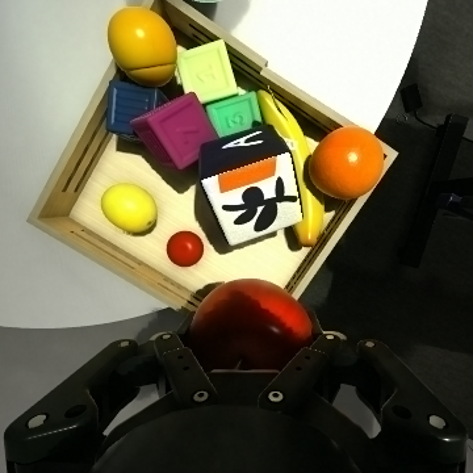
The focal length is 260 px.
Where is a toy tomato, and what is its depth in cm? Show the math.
Location: (191, 243)
Edges: (167, 248), (203, 248)
Apparent size = 203 - 167 = 36 px
True size ≈ 4.2 cm
Distance from the camera = focal length · true size / apparent size = 260 · 4.2 / 36 = 30.3 cm
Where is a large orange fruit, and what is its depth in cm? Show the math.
Location: (340, 155)
Edges: (323, 138), (372, 187)
Apparent size = √((372 - 323)² + (187 - 138)²) = 69 px
True size ≈ 6.7 cm
Distance from the camera = focal length · true size / apparent size = 260 · 6.7 / 69 = 25.2 cm
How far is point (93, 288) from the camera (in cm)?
35.2
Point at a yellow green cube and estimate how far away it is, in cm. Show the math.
Location: (199, 71)
Edges: (181, 84), (232, 69)
Apparent size = √((232 - 181)² + (84 - 69)²) = 53 px
True size ≈ 5.3 cm
Distance from the camera = focal length · true size / apparent size = 260 · 5.3 / 53 = 26.0 cm
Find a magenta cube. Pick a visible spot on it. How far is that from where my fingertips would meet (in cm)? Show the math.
Where the fingertips would meet: at (252, 321), depth ≈ 19.0 cm
Magenta cube: at (179, 146), depth ≈ 24.6 cm
Ahead = object depth - fingertip depth = 24.6 - 19.0 = 5.6 cm
Right of the fingertips ≈ -7.1 cm
Down from the fingertips ≈ -14.4 cm
Distance = √(ahead² + right² + down²) = √(5.6² + (-7.1)² + (-14.4)²) = 17.0 cm
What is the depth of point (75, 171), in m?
0.301
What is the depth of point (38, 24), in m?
0.309
